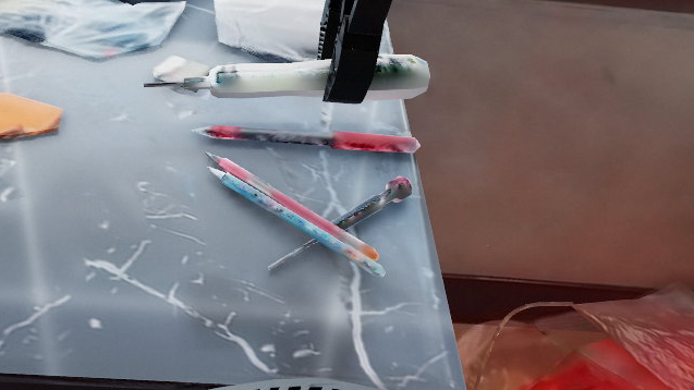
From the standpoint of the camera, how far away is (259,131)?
0.548 m

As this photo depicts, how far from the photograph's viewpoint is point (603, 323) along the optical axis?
98.7 centimetres

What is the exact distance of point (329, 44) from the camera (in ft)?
1.850

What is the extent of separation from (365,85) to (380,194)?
8.3 centimetres

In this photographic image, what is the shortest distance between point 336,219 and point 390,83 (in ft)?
0.446

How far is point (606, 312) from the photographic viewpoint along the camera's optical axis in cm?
100.1

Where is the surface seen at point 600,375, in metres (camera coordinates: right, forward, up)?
(0.361, 1.080, -0.256)

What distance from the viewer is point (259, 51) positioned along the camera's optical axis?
0.647 m

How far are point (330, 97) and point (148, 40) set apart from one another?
0.650 ft

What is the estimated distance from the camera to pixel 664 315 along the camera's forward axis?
1.014 metres

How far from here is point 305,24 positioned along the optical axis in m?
0.645

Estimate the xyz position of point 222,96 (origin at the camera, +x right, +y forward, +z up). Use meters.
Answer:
(-0.093, 0.549, 0.074)

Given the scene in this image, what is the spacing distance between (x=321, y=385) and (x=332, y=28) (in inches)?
19.02

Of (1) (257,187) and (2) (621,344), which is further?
(2) (621,344)

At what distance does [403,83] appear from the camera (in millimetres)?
568

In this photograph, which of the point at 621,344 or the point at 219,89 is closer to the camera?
the point at 219,89

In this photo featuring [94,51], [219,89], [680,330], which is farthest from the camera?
[680,330]
